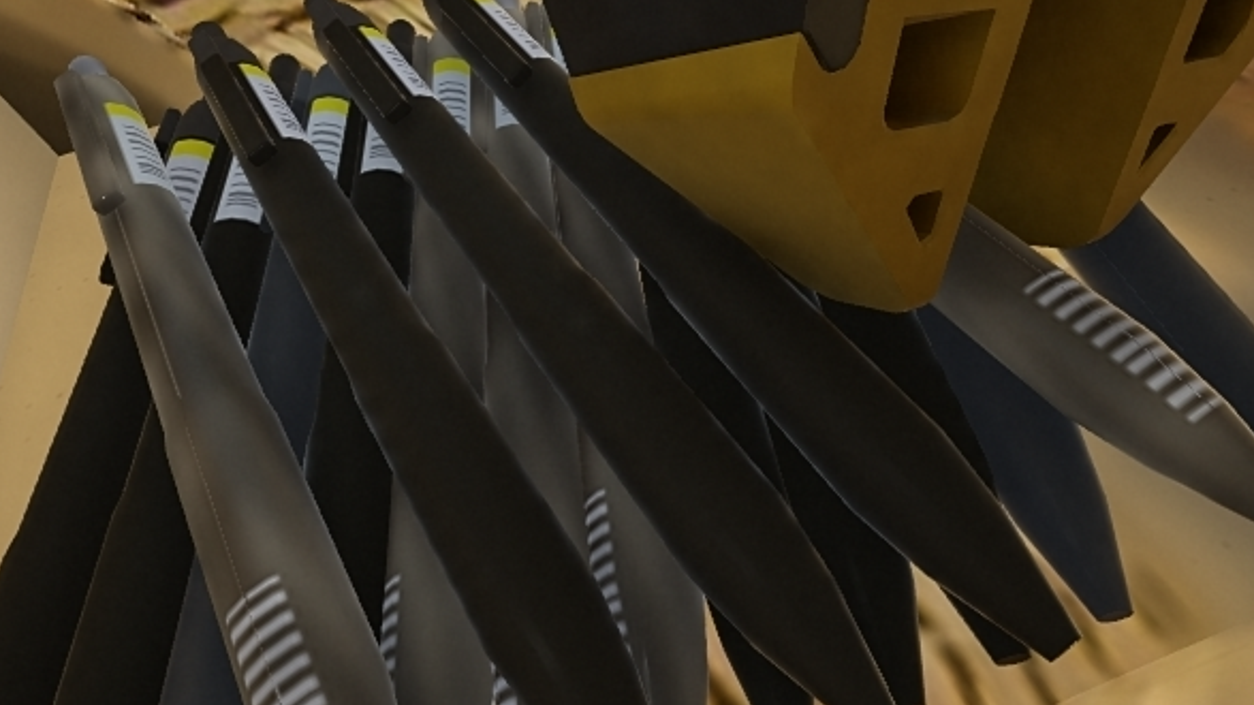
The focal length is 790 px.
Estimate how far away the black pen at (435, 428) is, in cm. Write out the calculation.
Physical size: about 1.1 cm
Edges: (384, 454), (484, 404)
Size in pixels = sqrt((484 - 384)^2 + (454 - 404)^2) = 112 px
Depth = focal length * physical size / size in pixels = 790 * 1.1 / 112 = 7.8 cm
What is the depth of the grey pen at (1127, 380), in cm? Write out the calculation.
Physical size: about 1.1 cm
Edges: (1091, 432), (1159, 337)
Size in pixels = sqrt((1159 - 1091)^2 + (432 - 337)^2) = 117 px
Depth = focal length * physical size / size in pixels = 790 * 1.1 / 117 = 7.4 cm
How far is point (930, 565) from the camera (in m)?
0.066
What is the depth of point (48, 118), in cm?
15.1
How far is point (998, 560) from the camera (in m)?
0.064
